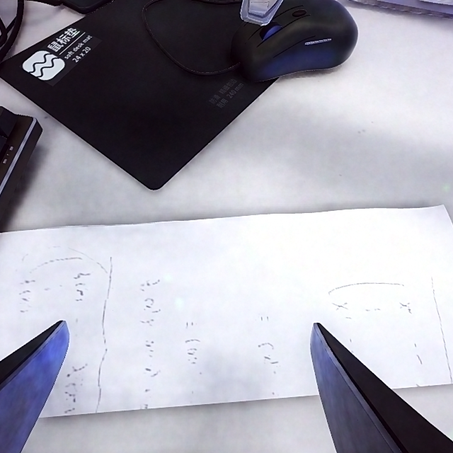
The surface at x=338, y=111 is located 0.232m from the end effector's fingertips.
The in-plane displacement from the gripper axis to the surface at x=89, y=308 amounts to 0.065m to the left and 0.033m down.
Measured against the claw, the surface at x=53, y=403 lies left.
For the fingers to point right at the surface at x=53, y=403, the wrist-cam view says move down.
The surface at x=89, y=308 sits 0.161m from the camera.
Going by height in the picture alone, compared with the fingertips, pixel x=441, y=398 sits lower.
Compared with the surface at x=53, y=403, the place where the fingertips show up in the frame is higher.
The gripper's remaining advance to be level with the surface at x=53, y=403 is 0.015m.
